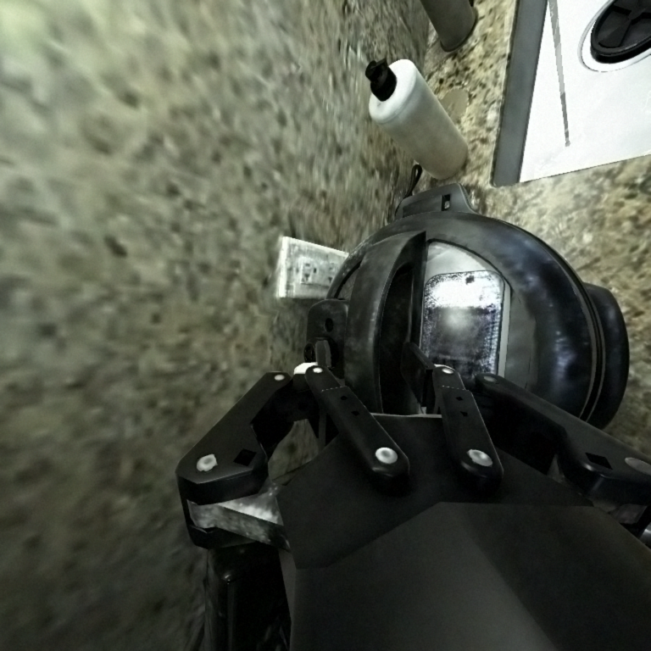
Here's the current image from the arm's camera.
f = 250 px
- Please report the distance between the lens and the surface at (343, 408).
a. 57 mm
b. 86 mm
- b
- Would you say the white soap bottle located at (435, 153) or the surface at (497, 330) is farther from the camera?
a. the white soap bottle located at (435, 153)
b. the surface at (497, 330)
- a
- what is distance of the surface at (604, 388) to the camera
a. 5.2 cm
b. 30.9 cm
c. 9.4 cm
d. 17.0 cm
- d
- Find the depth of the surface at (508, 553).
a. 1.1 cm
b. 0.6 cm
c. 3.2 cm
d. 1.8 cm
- c
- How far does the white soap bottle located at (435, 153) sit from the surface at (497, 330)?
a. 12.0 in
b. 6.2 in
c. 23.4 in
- a
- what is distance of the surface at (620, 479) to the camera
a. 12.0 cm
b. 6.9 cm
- b
